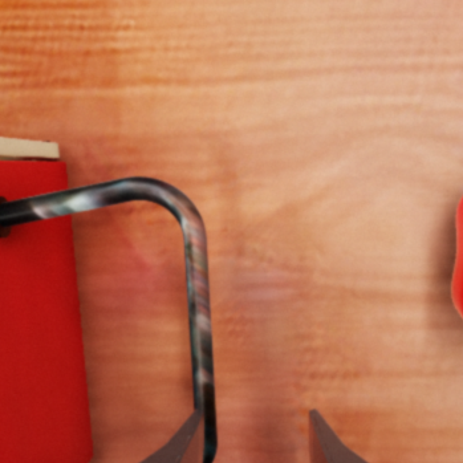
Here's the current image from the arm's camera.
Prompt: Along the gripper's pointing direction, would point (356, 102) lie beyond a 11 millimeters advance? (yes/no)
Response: Yes.

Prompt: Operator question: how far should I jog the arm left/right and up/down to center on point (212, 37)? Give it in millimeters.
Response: Left 17 millimeters / up 138 millimeters.

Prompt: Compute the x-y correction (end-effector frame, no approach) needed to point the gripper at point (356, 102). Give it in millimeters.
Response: Right 38 millimeters / up 114 millimeters.

